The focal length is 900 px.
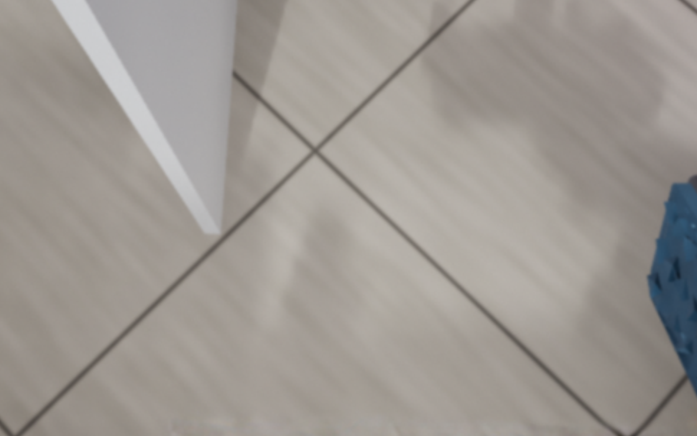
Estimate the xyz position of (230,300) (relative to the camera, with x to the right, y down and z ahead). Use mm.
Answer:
(-130, 90, 998)

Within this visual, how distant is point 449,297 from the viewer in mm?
1001

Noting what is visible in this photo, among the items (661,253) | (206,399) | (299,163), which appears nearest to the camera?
(661,253)

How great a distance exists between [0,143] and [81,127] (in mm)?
94

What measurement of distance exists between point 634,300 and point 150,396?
538mm

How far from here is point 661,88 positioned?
1.061m

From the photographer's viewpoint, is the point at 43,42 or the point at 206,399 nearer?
the point at 206,399

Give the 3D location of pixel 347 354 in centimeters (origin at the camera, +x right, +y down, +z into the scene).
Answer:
(-0.2, 14.8, 98.5)

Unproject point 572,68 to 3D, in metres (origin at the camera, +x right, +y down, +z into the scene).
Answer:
(0.267, -0.178, 1.067)

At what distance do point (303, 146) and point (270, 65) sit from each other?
10.9 centimetres

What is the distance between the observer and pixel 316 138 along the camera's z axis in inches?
41.07

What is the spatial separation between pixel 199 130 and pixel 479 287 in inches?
14.34

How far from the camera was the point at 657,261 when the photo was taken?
123mm

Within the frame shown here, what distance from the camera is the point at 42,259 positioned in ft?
3.303

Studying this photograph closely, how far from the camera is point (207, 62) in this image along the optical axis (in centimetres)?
87.7

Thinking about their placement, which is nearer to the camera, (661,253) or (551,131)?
(661,253)

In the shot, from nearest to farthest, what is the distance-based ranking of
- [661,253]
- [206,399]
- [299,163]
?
[661,253], [206,399], [299,163]

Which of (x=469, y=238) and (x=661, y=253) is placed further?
(x=469, y=238)

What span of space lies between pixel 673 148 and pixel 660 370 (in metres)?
0.254

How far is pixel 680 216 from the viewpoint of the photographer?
0.114 meters

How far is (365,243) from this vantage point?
3.328ft

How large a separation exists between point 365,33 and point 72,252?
425 millimetres

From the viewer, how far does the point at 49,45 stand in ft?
3.504
